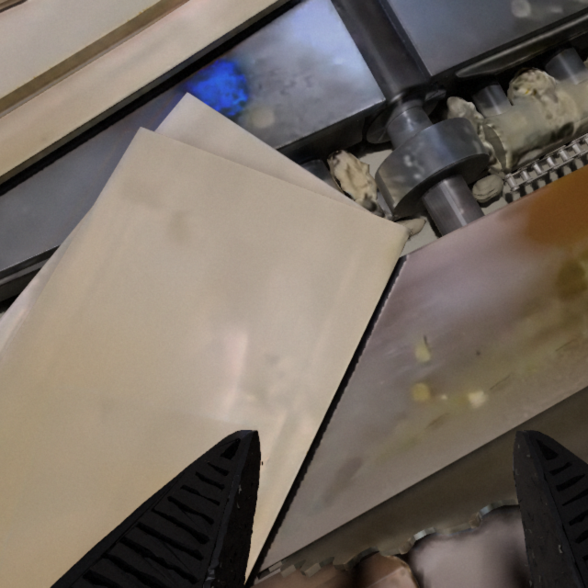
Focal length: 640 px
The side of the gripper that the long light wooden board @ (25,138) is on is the left.
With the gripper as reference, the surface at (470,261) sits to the right.
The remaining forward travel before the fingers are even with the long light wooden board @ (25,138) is 348 mm.
